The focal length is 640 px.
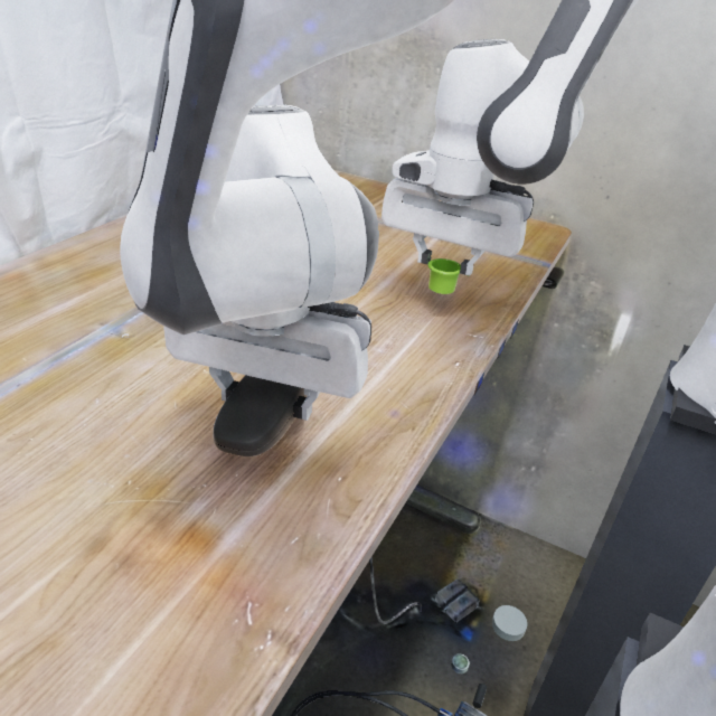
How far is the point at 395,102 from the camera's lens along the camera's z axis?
1.380m

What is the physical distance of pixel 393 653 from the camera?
1.431m

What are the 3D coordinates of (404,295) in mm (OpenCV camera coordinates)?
(74, -99, 1011)

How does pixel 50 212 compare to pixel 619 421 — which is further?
pixel 619 421

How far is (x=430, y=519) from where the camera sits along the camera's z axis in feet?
5.813

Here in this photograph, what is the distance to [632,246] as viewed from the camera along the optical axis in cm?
128.6

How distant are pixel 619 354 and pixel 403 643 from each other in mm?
814

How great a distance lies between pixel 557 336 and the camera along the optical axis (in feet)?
4.759

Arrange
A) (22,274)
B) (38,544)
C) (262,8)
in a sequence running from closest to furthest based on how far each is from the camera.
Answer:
(262,8), (38,544), (22,274)

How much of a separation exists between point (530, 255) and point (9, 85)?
0.897 meters

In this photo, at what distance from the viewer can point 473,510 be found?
181.3 cm

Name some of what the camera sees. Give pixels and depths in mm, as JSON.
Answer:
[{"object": "small green cup", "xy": [442, 280], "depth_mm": 913}]

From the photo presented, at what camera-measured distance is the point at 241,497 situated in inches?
24.74

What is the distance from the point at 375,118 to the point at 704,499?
1014 mm

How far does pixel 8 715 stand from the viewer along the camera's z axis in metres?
0.443

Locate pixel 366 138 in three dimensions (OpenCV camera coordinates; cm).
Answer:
(1.9, -50.1, 145.0)

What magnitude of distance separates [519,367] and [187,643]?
3.865 feet

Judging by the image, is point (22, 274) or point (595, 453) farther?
point (595, 453)
